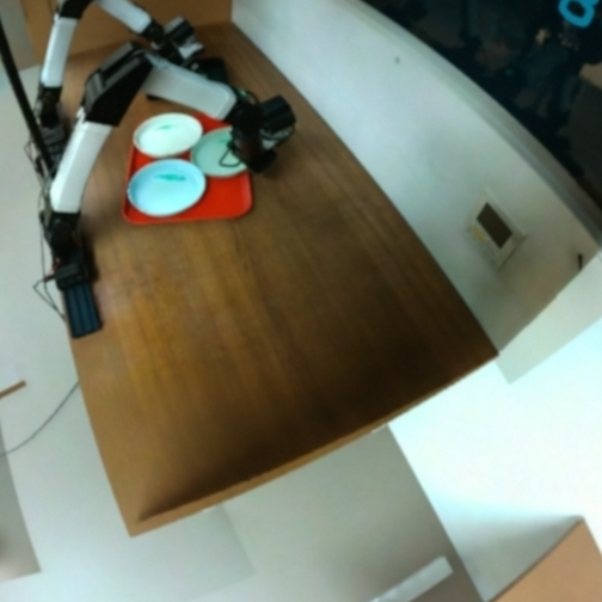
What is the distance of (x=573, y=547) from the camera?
0.647 metres

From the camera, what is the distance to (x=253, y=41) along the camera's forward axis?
4.627ft

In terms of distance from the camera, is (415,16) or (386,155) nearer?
(415,16)

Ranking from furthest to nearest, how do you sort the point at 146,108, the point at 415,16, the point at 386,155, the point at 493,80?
the point at 146,108, the point at 386,155, the point at 415,16, the point at 493,80

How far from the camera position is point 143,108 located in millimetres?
1133

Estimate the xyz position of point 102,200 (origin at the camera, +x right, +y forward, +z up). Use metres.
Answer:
(-0.478, 0.932, 0.244)

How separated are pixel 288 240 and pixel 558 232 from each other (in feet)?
1.821

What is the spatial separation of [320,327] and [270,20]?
1.092 metres

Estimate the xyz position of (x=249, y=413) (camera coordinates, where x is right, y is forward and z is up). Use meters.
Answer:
(-0.091, 0.727, -0.198)

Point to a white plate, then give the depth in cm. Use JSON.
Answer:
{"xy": [185, 129], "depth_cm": 108.3}

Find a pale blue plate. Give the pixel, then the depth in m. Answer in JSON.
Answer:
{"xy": [153, 190], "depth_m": 0.955}

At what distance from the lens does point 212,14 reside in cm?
145.2

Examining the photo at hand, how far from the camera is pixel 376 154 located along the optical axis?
3.355 feet

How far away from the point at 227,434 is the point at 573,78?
82.2 centimetres

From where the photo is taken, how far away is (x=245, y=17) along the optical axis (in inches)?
54.85

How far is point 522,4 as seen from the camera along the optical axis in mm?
521

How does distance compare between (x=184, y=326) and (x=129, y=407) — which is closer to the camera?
(x=129, y=407)

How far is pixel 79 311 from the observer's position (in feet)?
2.529

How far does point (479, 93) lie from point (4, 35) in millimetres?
914
